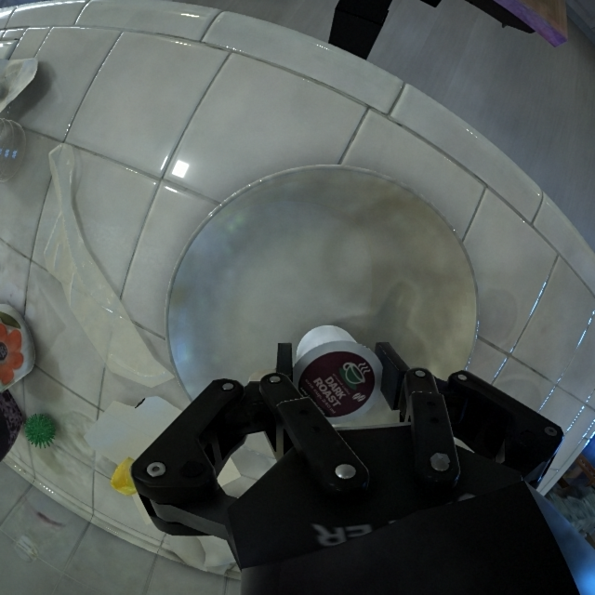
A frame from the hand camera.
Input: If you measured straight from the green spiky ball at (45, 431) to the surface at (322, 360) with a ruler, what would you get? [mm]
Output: 323 millimeters
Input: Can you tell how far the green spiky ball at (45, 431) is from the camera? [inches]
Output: 8.9 inches
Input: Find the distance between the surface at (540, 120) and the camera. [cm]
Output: 96.1 centimeters
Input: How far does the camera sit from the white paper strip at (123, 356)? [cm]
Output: 22.2 centimeters
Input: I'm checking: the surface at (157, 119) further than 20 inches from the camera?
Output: no
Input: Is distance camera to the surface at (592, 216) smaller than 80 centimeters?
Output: no
